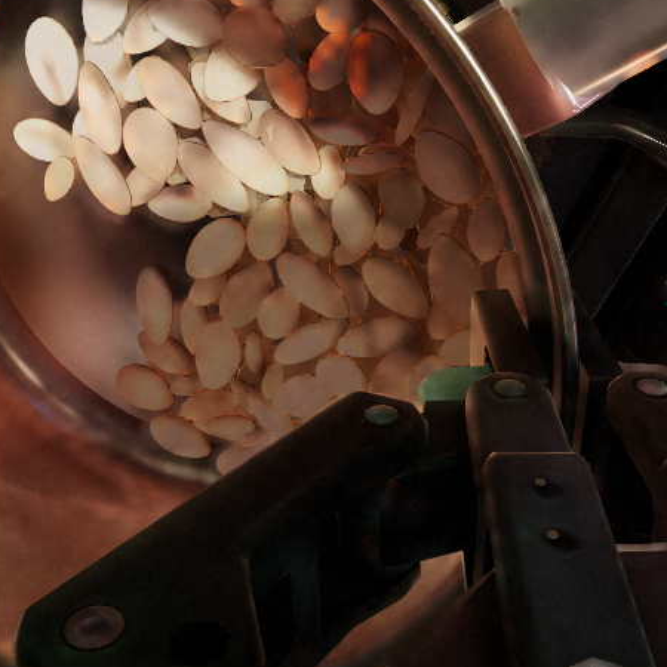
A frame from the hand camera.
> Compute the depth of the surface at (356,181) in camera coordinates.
~22 centimetres.
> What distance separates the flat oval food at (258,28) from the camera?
~21 centimetres.
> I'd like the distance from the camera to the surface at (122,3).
~22 centimetres.
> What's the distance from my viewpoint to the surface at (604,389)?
~13 centimetres.
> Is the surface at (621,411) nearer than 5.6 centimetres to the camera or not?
No.
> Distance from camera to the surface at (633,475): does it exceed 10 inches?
No.
